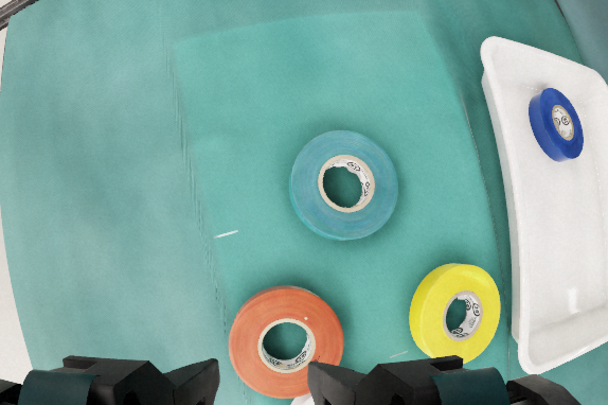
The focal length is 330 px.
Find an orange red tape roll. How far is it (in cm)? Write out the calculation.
Pixel: (251, 372)
Edge pixels: (242, 381), (325, 301)
Size in the image = sqrt((325 - 242)^2 + (381 - 301)^2) = 115 px
True size: about 7.5 cm
Distance = focal length * true size / size in the image = 330 * 7.5 / 115 = 21.5 cm
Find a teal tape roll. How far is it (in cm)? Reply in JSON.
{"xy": [379, 172], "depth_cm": 20.6}
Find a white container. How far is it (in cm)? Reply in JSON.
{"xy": [572, 293], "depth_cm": 23.7}
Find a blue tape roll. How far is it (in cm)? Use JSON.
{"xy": [550, 135], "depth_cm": 21.8}
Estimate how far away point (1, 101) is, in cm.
23.8
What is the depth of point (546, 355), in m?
0.203
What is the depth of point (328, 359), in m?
0.206
